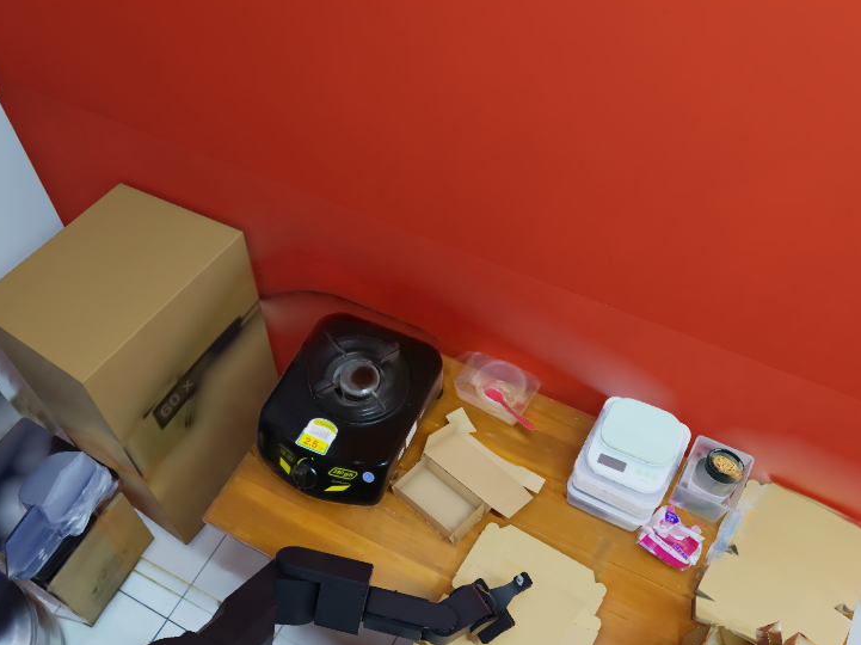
the depth at the brown cardboard box at column 462, row 509?
Approx. 1.63 m.
From this vantage point, how far off is the black gas stove at column 303, row 462?
Approx. 1.60 m.
Do you know how wide the black gas stove at column 303, row 462 is?
Approx. 0.31 m.
